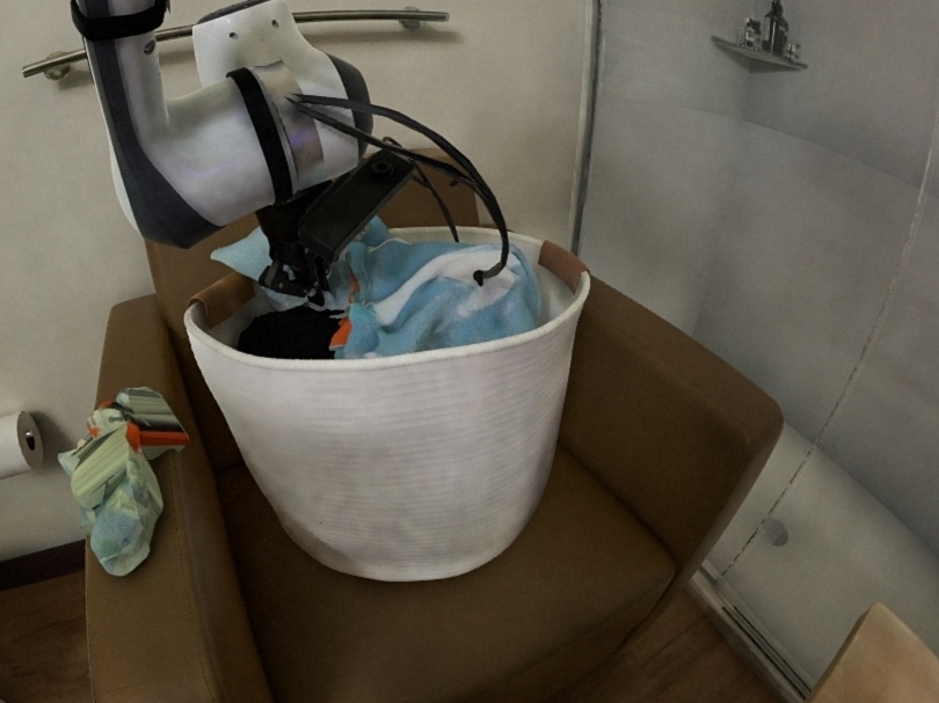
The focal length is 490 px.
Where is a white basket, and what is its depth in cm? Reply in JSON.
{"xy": [461, 436], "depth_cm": 41.7}
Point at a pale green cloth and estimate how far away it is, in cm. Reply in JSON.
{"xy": [118, 506], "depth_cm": 32.1}
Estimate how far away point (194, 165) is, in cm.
24.9
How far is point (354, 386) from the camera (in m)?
0.37
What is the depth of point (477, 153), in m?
0.94
